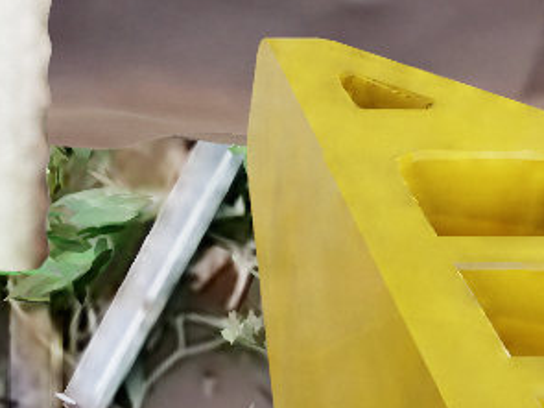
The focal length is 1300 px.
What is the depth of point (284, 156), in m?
0.091
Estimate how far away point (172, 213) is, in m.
1.195
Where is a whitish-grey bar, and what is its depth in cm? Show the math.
Pixel: (183, 226)
Edges: (129, 269), (171, 292)
Apparent size = √((171 - 129)² + (292 - 269)²) = 48 px
Actual size ≈ 4.5 cm
Depth = focal length × actual size / apparent size = 1300 × 4.5 / 48 = 121.9 cm
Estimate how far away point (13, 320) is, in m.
1.292
